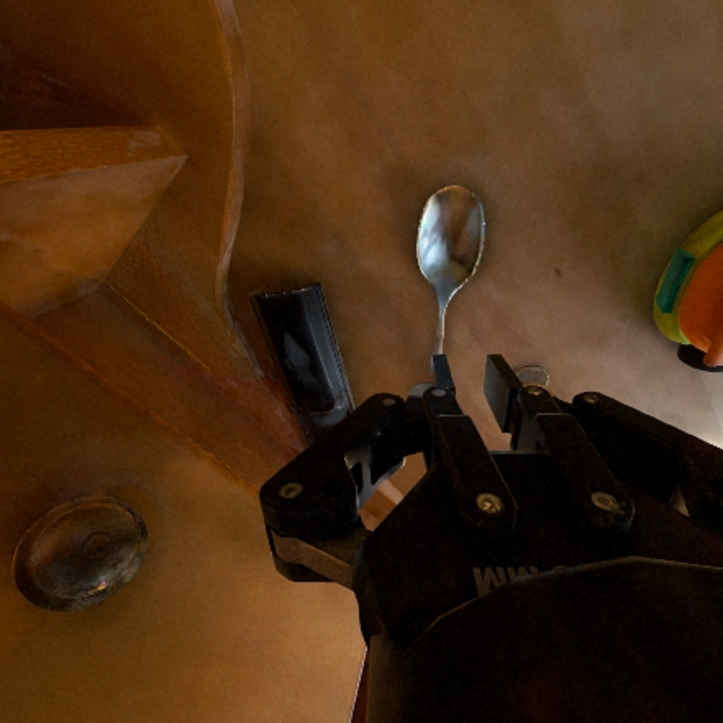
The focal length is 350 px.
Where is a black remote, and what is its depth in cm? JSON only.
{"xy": [325, 400], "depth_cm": 27.0}
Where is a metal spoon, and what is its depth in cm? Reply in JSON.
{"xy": [448, 246], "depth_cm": 21.3}
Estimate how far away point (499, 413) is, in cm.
15.1
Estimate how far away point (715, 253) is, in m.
0.164
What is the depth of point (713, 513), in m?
0.086
